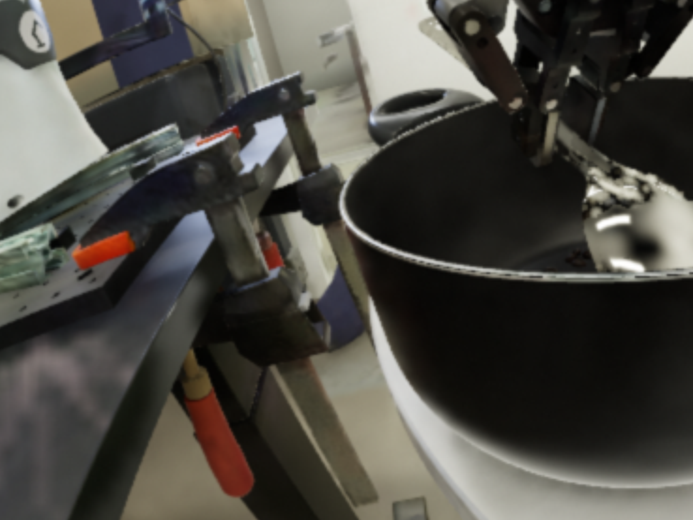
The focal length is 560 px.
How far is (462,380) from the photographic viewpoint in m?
0.173

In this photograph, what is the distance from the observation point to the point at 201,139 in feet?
1.479

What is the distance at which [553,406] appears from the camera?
151mm

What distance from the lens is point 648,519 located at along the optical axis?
0.163m

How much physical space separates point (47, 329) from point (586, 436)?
24.1 centimetres

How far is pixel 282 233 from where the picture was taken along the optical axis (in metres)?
1.814

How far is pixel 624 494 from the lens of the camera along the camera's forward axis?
176mm

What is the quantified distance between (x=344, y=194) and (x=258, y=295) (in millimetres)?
76

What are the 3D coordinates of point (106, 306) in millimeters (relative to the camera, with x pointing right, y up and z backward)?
(-110, -18, -240)

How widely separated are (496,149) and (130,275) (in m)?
0.222

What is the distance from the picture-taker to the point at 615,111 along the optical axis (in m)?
0.316

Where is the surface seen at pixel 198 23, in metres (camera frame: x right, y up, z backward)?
(-0.387, 0.587, -1.292)

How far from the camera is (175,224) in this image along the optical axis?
12.57 inches

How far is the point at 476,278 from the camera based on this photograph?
0.144 m

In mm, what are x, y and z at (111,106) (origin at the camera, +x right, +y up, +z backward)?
(-642, 422, -1400)
